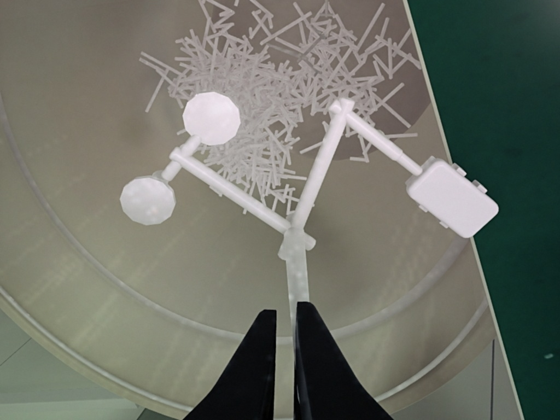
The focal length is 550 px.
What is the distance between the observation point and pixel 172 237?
821 millimetres

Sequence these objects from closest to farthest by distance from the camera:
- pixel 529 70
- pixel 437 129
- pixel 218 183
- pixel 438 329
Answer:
1. pixel 218 183
2. pixel 529 70
3. pixel 438 329
4. pixel 437 129

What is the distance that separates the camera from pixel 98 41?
78.1 cm

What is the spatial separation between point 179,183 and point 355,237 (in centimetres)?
30.0

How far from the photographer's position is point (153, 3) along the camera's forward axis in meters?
0.858

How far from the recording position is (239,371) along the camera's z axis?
8.3cm

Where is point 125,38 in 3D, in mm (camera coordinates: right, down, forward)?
(-234, -260, 829)

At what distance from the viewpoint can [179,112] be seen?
3.131 feet

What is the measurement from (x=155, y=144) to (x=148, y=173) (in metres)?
0.057

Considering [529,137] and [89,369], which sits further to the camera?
[89,369]

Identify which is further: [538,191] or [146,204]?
[538,191]

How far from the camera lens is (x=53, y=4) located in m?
0.677

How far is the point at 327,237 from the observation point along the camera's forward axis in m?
0.850

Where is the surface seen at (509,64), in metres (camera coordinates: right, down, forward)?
(0.071, -0.045, 0.169)

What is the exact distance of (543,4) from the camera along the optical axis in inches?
6.26

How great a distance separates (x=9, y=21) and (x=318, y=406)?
0.686m

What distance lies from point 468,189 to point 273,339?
0.077 metres

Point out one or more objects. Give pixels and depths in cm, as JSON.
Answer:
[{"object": "white runner", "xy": [432, 196], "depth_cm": 14.7}]
